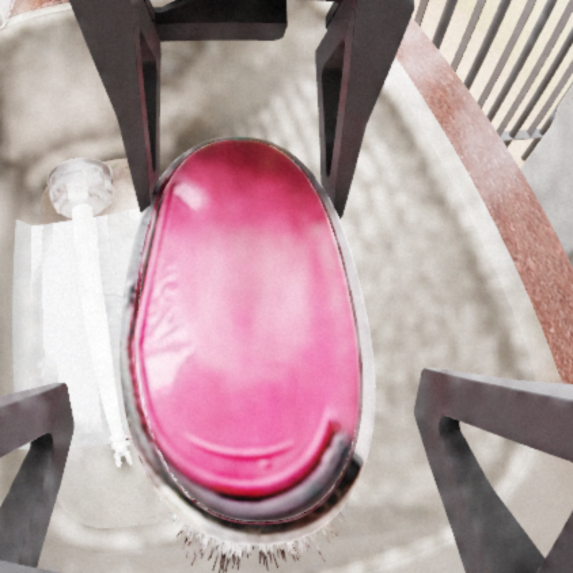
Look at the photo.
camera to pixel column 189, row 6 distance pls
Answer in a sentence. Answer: That's 0.145 metres.
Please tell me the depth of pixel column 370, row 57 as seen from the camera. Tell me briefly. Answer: About 0.123 metres from the camera.
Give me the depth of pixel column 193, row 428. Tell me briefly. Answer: Roughly 0.097 metres from the viewpoint.
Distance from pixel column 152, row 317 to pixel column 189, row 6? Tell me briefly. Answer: Approximately 0.119 metres.
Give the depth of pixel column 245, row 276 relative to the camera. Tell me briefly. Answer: Estimated at 0.118 metres.
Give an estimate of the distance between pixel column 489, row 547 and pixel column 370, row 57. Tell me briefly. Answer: Roughly 0.131 metres.
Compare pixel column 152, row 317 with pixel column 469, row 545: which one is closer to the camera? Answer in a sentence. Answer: Pixel column 469, row 545 is nearer the lens.
